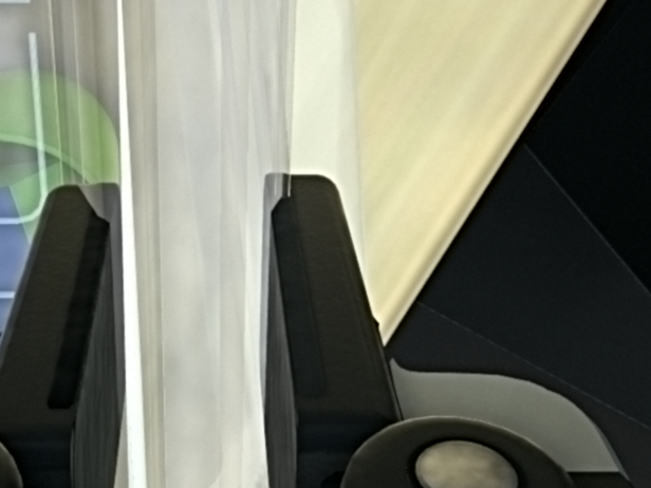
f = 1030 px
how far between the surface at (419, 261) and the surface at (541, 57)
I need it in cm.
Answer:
Roughly 7.0 centimeters in a straight line.
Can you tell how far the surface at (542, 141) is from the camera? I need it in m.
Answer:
That's 1.061 meters.
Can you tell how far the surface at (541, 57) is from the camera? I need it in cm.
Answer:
The camera is 29.5 centimeters from the surface at (541, 57).
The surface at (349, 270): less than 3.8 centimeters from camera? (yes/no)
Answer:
no
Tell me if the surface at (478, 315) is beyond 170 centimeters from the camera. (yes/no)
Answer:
no
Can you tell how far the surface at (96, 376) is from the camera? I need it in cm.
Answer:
7.2 centimeters.
